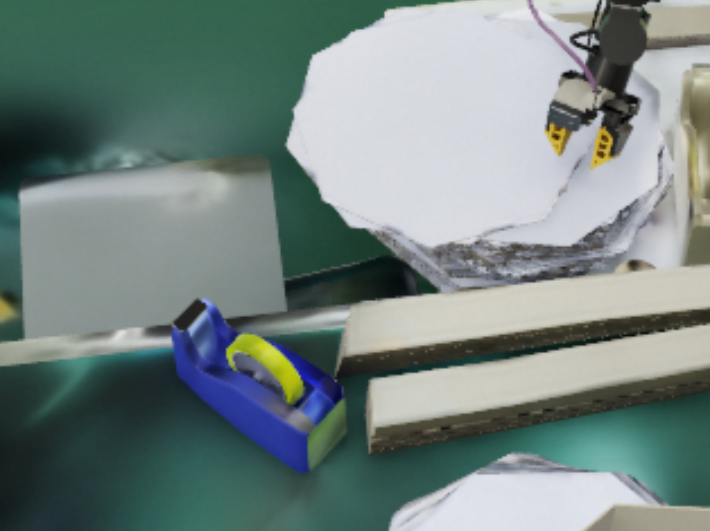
- What's the 3D distance the point at (23, 493) to the blue tape dispenser at (270, 376)? Give it in m. Answer in a sentence.
- As the crow flies, the point at (23, 493) to the blue tape dispenser at (270, 376) is 0.31 meters.
- Find the depth of the point at (451, 215). Give it in m. Answer in a sentence.
- Measured from the camera, the point at (451, 215) is 2.59 meters away.
- How far off is the point at (157, 299) from whoever took this picture? Give it in m. Answer in a sentence.
- The depth of the point at (157, 299) is 3.00 meters.
- If I drew a straight line from the point at (433, 62) to the point at (157, 299), how long would it be? Give it in m. Answer in a sentence.
- Between the point at (433, 62) and the point at (157, 299), the distance is 0.56 meters.
- Please report the distance between the lens and the point at (433, 62). Give it in m. Answer in a sentence.
- Looking through the camera, the point at (433, 62) is about 2.72 meters away.
- distance camera the point at (362, 455)
Give it in m. Answer in a sentence.
- The photo places the point at (362, 455) at a depth of 2.38 meters.
- What is the distance between the camera and the blue tape dispenser at (270, 376)? Give it in m. Answer in a sentence.
- The blue tape dispenser at (270, 376) is at a depth of 2.33 meters.
